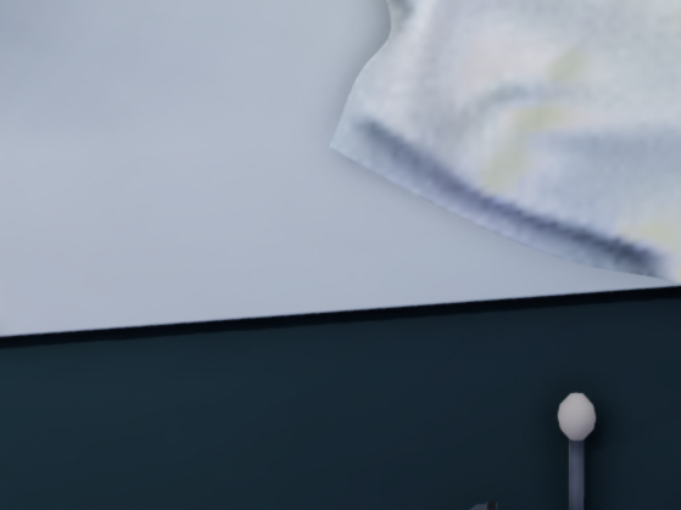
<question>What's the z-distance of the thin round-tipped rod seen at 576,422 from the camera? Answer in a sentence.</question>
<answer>Its depth is about 0.182 meters.</answer>
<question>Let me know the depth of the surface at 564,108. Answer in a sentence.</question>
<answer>I'd estimate 0.173 meters.</answer>
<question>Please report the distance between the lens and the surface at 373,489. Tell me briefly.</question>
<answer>Depth: 0.191 meters.</answer>
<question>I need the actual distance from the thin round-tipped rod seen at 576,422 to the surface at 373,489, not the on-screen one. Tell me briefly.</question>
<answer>Straight line: 0.033 meters.</answer>
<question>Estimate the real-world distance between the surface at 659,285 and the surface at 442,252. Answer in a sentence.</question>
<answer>I get 0.033 meters.</answer>
